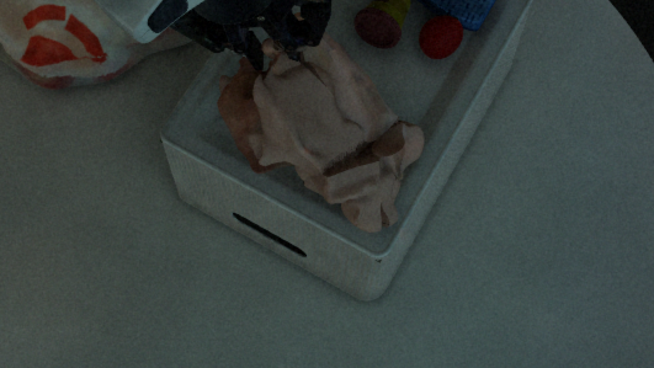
Q1. How far is the spot at 249,104 from me, looking through this camera?
1. 1108 mm
2. 1747 mm
3. 703 mm
A1. 3. 703 mm

Q2. What is the distance between the camera and the spot at 139,150?
1. 379 mm
2. 986 mm
3. 611 mm
A2. 2. 986 mm

Q3. What's the range from the camera to the spot at 618,296?
1. 927 mm
2. 578 mm
A3. 1. 927 mm

Q4. Find the real distance, not the image one, between the spot at 164,105 and the spot at 249,104.
1. 546 mm
2. 334 mm
A4. 2. 334 mm

Q5. i need the depth for the spot at 274,129
1. 1046 mm
2. 692 mm
3. 1581 mm
A5. 2. 692 mm

Q6. The spot at 132,347 is how far from the camera?
1. 613 mm
2. 906 mm
A6. 2. 906 mm

